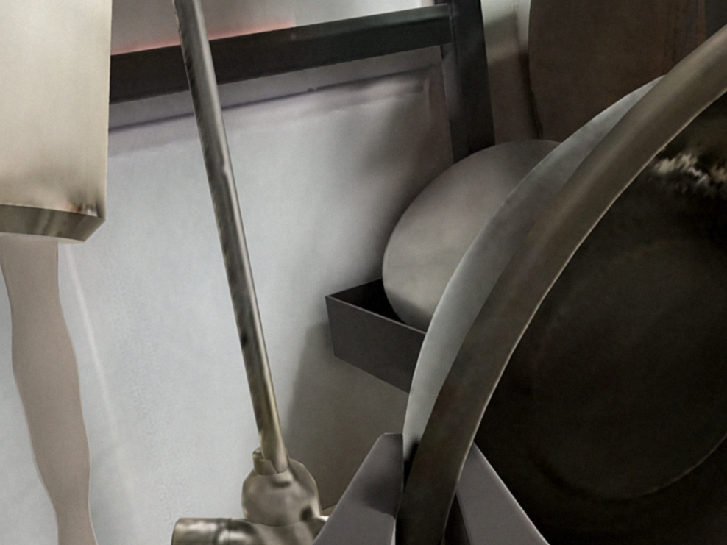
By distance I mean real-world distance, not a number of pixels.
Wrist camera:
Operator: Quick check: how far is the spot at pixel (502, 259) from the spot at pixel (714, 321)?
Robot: The real-world distance between the spot at pixel (502, 259) and the spot at pixel (714, 321) is approximately 8.1 centimetres.
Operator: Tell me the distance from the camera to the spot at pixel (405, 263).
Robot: From where the picture was taken, the spot at pixel (405, 263) is about 40.5 centimetres away.
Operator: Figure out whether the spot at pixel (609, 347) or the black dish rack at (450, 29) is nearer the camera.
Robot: Measured from the camera, the closer of the black dish rack at (450, 29) and the spot at pixel (609, 347) is the spot at pixel (609, 347).
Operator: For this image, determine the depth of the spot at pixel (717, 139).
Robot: The distance from the camera to the spot at pixel (717, 139) is 14.6 centimetres.
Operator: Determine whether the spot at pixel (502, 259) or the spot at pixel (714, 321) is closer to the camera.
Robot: The spot at pixel (502, 259) and the spot at pixel (714, 321) differ in depth, and the closer of them is the spot at pixel (502, 259).
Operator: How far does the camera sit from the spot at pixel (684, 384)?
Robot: The distance between the lens and the spot at pixel (684, 384) is 16.2 centimetres.
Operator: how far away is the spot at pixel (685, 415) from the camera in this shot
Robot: Relative to the camera, the spot at pixel (685, 415) sits at a depth of 16.4 centimetres.
